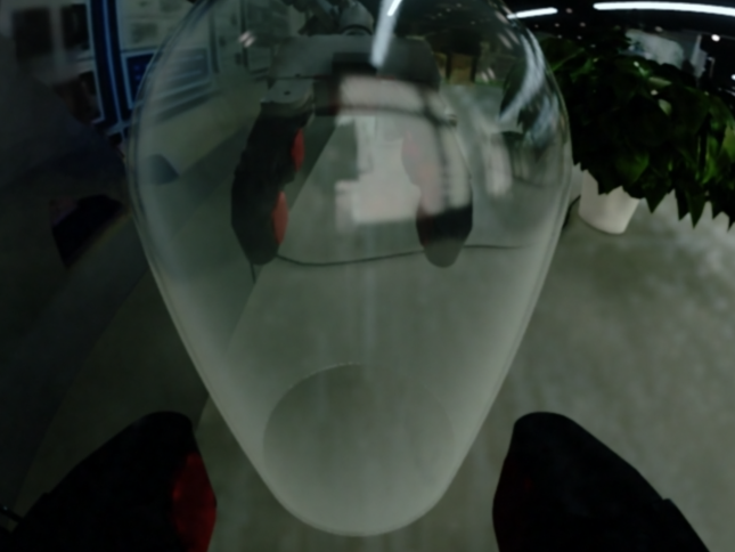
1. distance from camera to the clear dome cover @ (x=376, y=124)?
5.0 cm.
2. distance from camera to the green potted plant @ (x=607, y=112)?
29.5 cm.
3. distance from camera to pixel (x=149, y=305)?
147.2 cm.
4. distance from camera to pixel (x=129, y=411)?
99.9 cm.
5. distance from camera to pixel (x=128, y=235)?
151.9 cm.
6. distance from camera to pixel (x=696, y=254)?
47.1 cm.
